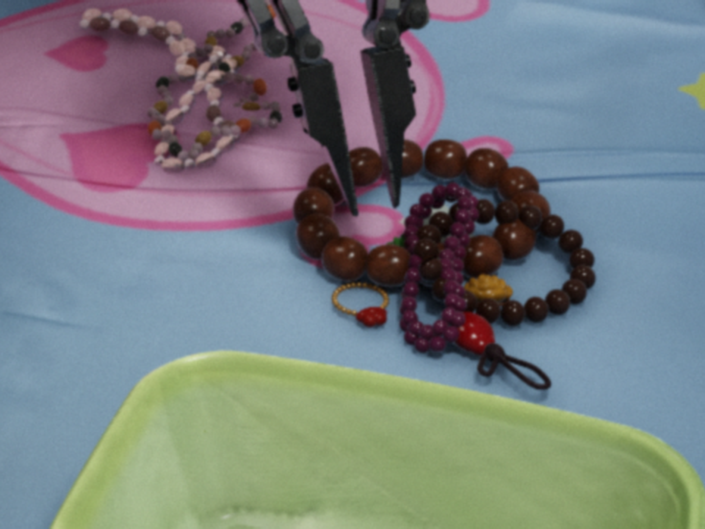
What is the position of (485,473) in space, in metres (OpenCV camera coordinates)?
(0.043, 0.068, 0.651)

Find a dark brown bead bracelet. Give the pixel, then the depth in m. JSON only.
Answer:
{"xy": [577, 276], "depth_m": 0.772}

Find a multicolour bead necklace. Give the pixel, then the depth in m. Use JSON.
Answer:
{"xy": [181, 155], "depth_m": 0.842}

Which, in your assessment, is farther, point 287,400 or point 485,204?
point 485,204

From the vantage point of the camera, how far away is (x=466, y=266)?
2.546ft

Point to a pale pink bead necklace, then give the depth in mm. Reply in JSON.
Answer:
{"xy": [201, 85], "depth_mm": 889}

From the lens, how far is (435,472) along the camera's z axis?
0.66m

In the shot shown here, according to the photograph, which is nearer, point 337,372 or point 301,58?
point 337,372

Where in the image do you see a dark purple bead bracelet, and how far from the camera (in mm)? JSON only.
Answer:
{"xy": [413, 335], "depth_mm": 748}

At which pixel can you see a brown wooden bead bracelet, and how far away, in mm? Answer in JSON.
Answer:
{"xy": [319, 216], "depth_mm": 789}

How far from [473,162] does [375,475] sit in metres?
0.20

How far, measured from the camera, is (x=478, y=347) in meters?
0.74

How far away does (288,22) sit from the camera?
727 mm

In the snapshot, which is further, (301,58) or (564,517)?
(301,58)

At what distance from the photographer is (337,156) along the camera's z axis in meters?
0.74

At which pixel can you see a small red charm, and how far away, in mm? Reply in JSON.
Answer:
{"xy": [366, 319], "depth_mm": 755}

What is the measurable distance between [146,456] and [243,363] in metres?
0.04

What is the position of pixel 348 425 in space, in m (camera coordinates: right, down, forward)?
(-0.001, 0.053, 0.657)

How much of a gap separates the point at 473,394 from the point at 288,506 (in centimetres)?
7.6

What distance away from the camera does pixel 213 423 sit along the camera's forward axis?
0.66 metres

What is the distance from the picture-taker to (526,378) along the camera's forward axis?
72.3 centimetres

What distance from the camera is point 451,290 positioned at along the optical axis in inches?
29.53

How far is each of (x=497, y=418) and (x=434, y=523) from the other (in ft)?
0.14
